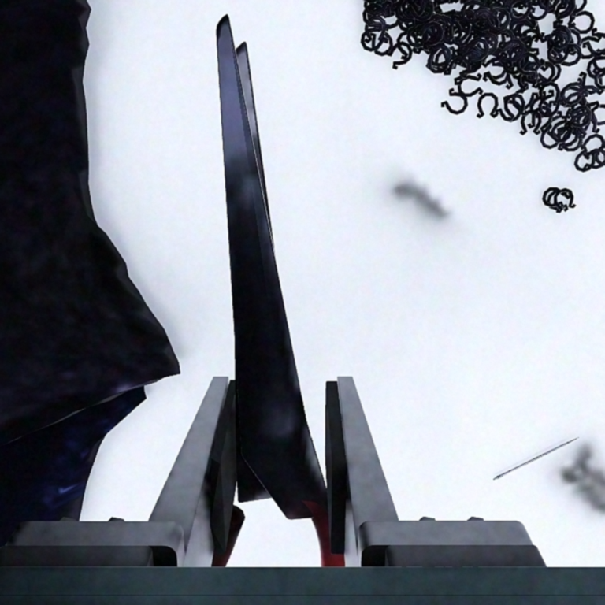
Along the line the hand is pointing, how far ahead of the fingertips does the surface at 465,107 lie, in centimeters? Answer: 8.4
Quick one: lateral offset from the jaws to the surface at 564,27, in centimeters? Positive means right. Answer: 9.3
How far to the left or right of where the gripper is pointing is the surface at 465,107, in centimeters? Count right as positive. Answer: 6.2
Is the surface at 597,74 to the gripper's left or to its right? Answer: right
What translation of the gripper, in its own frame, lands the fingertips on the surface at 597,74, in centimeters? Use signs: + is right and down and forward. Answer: 10.6, -8.7, 8.4
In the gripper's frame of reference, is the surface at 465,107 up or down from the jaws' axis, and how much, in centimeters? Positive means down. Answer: -7.6
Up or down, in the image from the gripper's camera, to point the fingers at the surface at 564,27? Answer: up
